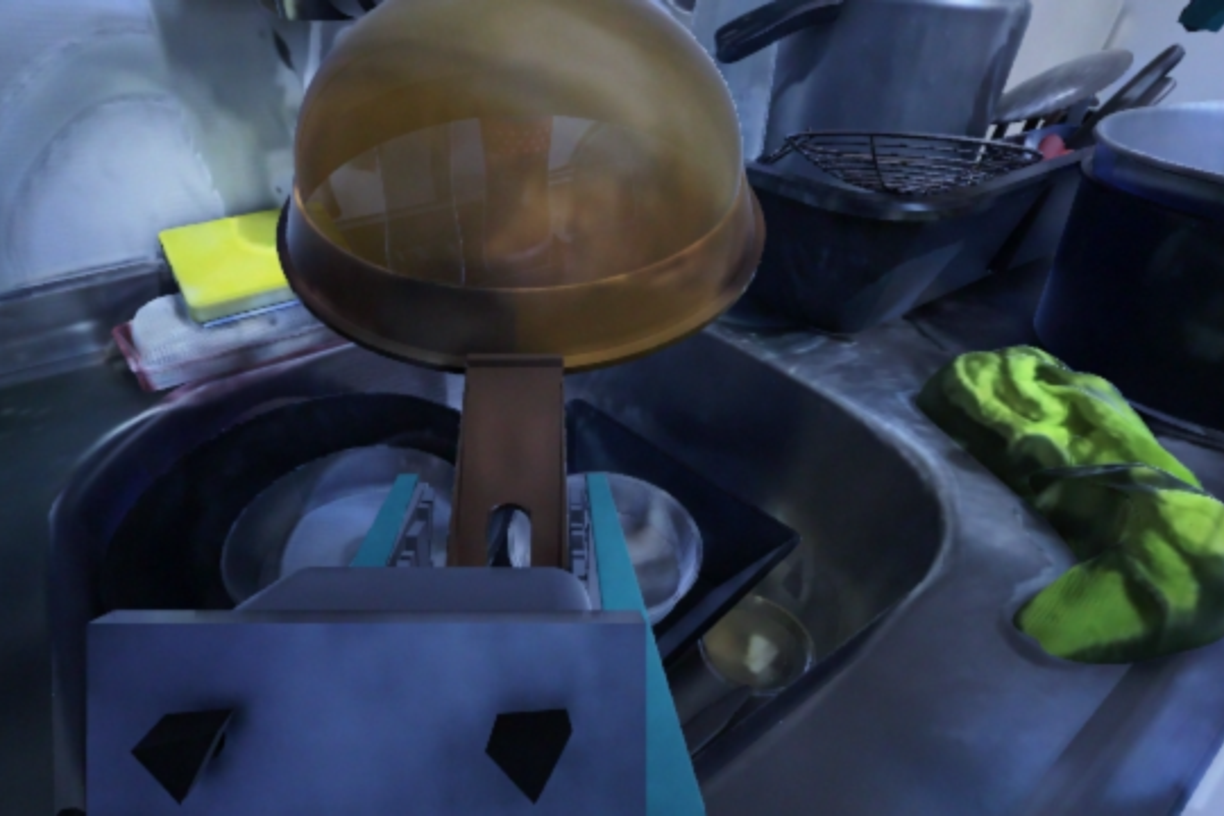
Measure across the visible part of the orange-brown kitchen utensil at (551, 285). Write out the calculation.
Physical size ≈ 15.2 cm
Opposite edges: (290, 285), (747, 285)
Apparent size = 747 − 290 = 457 px
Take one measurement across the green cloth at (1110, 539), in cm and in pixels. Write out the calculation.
Physical size ≈ 16.6 cm
Opposite edges: (1025, 346), (1162, 656)
Apparent size = √((1162 − 1025)² + (656 − 346)²) = 339 px
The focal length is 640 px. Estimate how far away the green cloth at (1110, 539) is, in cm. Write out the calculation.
Depth = focal length × physical size / apparent size = 640 × 16.6 / 339 = 31.3 cm
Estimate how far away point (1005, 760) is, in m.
0.217
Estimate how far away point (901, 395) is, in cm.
39.3
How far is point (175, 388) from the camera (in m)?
0.394
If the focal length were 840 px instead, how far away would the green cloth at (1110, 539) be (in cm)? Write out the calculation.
Depth = focal length × physical size / apparent size = 840 × 16.6 / 339 = 41.1 cm
